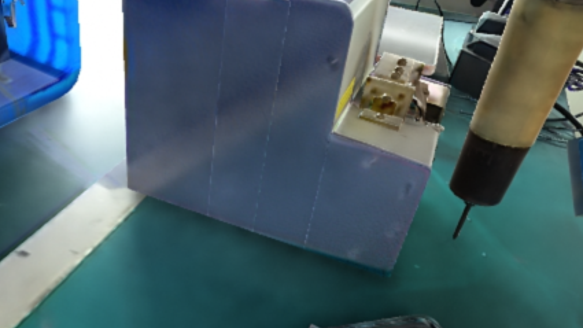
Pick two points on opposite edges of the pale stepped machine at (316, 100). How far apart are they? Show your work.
True size ~ 18.9 cm
Edge pixels: (123, 54), (440, 130)
Size in pixels = sqrt((440 - 123)**2 + (130 - 54)**2) = 326 px
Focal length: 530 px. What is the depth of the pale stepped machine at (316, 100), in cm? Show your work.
Depth = focal length * true size / size in pixels = 530 * 18.9 / 326 = 30.7 cm
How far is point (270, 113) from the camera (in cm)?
28.9
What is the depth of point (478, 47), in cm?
55.7
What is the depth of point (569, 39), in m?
0.268
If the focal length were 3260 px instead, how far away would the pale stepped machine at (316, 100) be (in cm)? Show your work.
Depth = focal length * true size / size in pixels = 3260 * 18.9 / 326 = 189.0 cm
